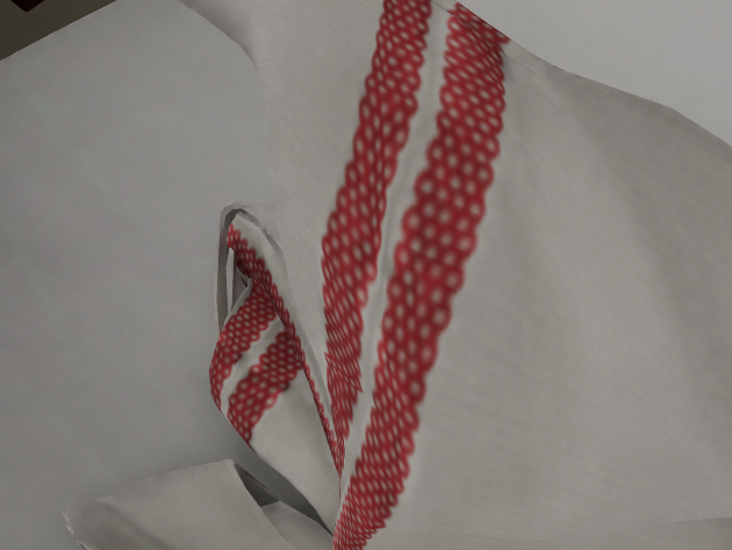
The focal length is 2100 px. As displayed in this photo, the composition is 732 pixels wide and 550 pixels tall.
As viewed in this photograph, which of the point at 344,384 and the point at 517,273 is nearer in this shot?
the point at 517,273

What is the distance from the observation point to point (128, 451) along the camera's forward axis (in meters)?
0.43

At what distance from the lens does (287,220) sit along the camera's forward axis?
32.5cm

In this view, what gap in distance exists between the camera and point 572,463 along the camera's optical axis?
299mm

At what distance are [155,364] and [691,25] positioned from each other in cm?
16.3

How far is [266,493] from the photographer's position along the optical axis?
15.86 inches

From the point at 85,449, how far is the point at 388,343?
145mm

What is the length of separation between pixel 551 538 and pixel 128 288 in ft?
0.62

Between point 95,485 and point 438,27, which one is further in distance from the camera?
point 95,485

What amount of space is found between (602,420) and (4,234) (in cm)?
23.8

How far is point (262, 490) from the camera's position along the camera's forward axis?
1.322 ft

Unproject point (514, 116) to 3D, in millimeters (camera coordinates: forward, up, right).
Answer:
(292, 22, 21)

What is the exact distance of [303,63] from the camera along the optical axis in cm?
31.7

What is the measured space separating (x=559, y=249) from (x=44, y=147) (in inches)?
9.97

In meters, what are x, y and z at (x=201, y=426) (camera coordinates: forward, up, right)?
(0.438, -0.031, -0.034)

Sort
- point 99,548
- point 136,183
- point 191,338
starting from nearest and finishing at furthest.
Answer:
point 99,548 → point 191,338 → point 136,183

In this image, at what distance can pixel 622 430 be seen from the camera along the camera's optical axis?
0.950ft

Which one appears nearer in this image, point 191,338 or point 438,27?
point 438,27

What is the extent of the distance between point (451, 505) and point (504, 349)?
26 mm

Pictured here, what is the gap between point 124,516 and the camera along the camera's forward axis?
381mm

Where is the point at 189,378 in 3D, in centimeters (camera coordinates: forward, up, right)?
(44.9, -2.2, -3.8)

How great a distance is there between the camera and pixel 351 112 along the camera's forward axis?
0.31m

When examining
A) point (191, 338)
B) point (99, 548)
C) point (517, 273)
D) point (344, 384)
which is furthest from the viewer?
point (191, 338)
